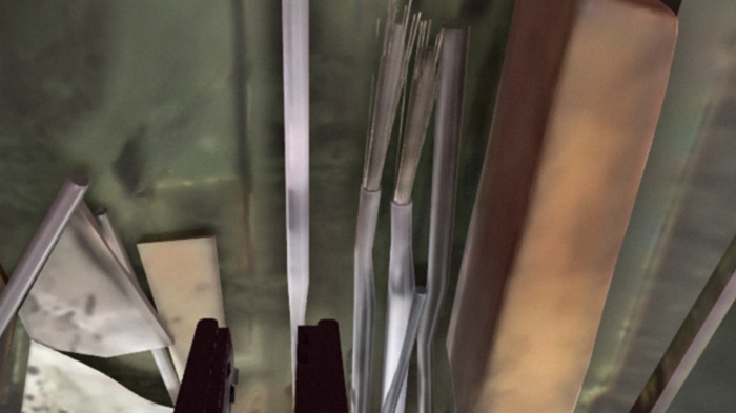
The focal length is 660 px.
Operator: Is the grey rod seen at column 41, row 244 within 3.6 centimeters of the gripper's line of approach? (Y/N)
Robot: N
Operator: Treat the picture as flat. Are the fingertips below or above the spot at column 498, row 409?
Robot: above
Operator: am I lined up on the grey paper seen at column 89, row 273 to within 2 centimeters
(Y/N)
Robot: N
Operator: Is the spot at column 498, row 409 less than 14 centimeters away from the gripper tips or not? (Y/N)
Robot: Y
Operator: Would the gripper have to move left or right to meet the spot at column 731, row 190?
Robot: right
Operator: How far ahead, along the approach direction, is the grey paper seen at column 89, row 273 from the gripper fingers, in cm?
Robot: 3.0 centimeters
